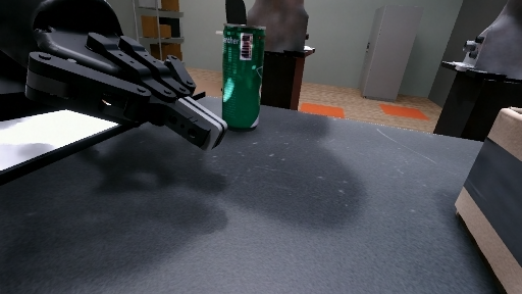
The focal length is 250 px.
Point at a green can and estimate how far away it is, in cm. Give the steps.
Location: (247, 90)
Opposite edges: (241, 131), (244, 24)
Span in the image = √((244 - 241)² + (131 - 24)²) = 107 px
Actual span ≈ 12.9 cm
Depth = focal length × actual span / span in the image = 250 × 12.9 / 107 = 30.1 cm
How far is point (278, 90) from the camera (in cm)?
60.4
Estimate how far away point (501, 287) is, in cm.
15.3
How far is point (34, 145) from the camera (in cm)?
27.5
